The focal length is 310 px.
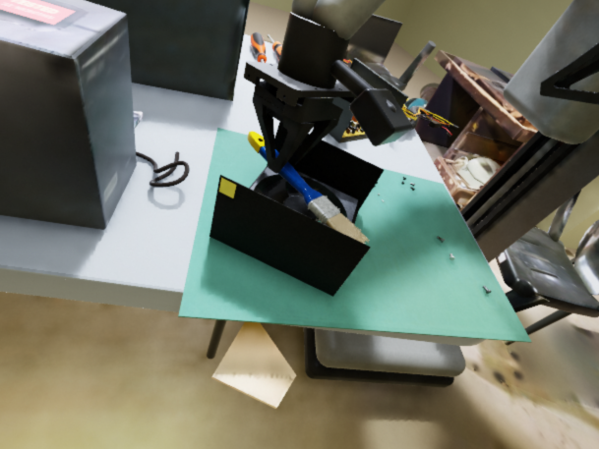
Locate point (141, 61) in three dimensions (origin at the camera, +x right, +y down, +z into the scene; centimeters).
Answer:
(-22.7, -23.4, 44.6)

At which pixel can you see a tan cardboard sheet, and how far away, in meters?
(242, 365), 0.286 meters

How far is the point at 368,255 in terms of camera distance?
37.2 centimetres

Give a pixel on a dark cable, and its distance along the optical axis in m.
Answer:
(157,185), 0.322 m

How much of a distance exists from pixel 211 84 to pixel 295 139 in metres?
0.280

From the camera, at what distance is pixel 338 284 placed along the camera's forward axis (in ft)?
0.985

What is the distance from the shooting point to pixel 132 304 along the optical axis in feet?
0.931

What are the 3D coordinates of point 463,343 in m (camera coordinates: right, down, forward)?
(0.196, 0.142, 0.369)

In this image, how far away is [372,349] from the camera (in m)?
0.851

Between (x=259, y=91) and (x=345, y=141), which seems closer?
(x=259, y=91)

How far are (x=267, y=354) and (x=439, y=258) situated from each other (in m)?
0.255

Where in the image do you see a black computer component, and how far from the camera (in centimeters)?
[328, 252], 27.7 centimeters

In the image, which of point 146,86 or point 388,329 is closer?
point 388,329

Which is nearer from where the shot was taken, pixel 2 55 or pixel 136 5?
pixel 2 55

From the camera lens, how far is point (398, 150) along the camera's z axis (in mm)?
596

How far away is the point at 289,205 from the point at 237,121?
21.4 centimetres

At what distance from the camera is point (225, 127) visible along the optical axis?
46.5 centimetres

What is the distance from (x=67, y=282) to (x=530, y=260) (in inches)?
48.67

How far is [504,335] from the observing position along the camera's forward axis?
35.4cm

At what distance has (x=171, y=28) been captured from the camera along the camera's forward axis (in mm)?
425

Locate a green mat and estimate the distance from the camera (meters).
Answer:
(449, 295), 0.370 meters
